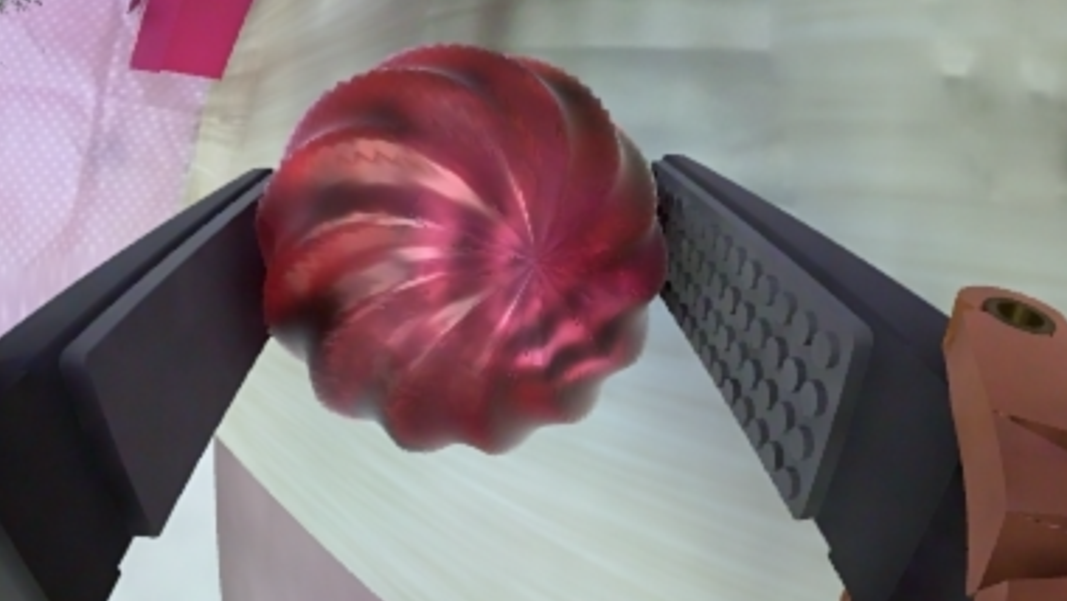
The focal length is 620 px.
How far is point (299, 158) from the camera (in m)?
0.070
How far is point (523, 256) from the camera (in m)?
0.065
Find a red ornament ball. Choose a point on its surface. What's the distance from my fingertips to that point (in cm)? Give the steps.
Where the fingertips would meet: at (469, 210), depth ~ 10.8 cm
Red ornament ball: at (464, 299), depth ~ 6.5 cm
Ahead = object depth - fingertip depth = 6.5 - 10.8 = -4.3 cm
Right of the fingertips ~ 0.2 cm
Down from the fingertips ~ 1.6 cm
Total distance = sqrt(ahead**2 + right**2 + down**2) = sqrt((-4.3)**2 + 0.2**2 + 1.6**2) = 4.6 cm
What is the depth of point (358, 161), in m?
0.067
